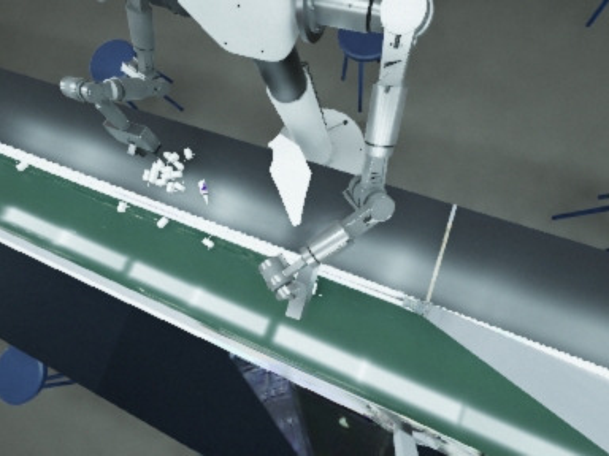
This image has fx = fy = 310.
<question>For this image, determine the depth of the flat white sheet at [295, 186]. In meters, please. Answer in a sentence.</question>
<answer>From where the picture was taken, the flat white sheet at [295, 186] is about 1.2 metres away.</answer>
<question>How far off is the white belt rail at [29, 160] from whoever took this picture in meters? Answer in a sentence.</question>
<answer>From the viewpoint of this photo, the white belt rail at [29, 160] is 1.5 metres away.</answer>
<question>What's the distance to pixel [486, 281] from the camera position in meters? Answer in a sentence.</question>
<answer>Pixel [486, 281] appears at a camera distance of 1.0 metres.</answer>
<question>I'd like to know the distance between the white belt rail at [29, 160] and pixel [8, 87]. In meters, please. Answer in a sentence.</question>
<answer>The estimated distance from pixel [8, 87] to the white belt rail at [29, 160] is 0.4 metres.</answer>
